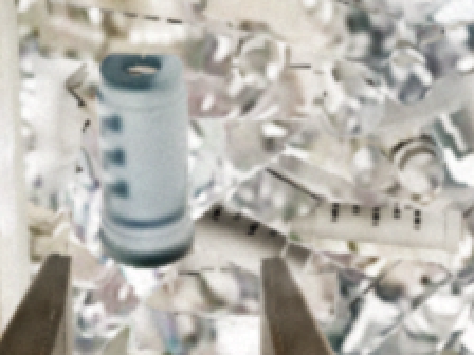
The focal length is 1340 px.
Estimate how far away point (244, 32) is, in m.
0.19
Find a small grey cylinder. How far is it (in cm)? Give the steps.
Position in the image: (147, 229)
Opposite edges: (143, 57), (146, 267)
Apparent size = √((146 - 143)² + (267 - 57)²) = 210 px
Real size ≈ 3.1 cm
Depth = focal length · real size / apparent size = 1340 · 3.1 / 210 = 19.8 cm
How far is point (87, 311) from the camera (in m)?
0.22
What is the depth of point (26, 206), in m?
0.21
